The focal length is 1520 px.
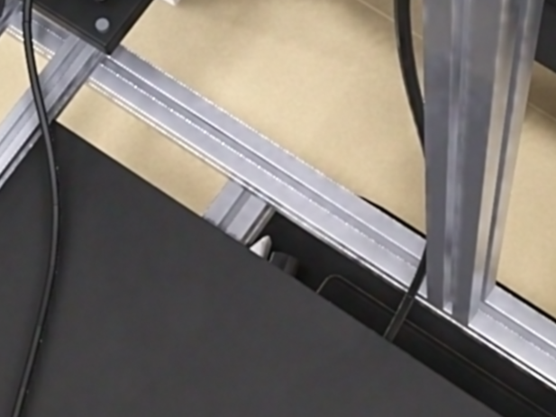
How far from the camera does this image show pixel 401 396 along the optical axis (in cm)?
88.7

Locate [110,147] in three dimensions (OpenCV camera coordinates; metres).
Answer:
(-0.189, -0.069, 1.727)

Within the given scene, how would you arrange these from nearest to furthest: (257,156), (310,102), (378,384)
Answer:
1. (378,384)
2. (257,156)
3. (310,102)

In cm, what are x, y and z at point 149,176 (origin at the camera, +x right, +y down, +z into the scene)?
(-14.4, -3.5, 171.2)

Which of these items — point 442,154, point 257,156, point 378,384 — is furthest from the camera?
point 257,156

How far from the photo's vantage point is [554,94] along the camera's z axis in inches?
66.66

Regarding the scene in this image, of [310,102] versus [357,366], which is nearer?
[357,366]

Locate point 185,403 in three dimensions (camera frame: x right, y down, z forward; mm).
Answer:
(-55, 116, 899)

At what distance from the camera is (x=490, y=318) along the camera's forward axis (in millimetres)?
901

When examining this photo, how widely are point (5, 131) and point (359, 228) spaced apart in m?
0.226

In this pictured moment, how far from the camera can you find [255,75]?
1.734 metres

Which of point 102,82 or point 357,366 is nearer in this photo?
point 357,366

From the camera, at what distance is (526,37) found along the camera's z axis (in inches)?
20.52

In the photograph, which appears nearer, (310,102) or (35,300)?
(35,300)

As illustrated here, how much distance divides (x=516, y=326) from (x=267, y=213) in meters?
0.182

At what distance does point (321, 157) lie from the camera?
1699mm

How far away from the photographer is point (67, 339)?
3.008 feet

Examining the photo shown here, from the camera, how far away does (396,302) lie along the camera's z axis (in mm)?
1439

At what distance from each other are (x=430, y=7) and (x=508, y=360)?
0.459m

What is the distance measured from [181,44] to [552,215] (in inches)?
18.36

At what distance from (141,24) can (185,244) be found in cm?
87.7

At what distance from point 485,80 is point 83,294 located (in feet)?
1.491

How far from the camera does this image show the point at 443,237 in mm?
749
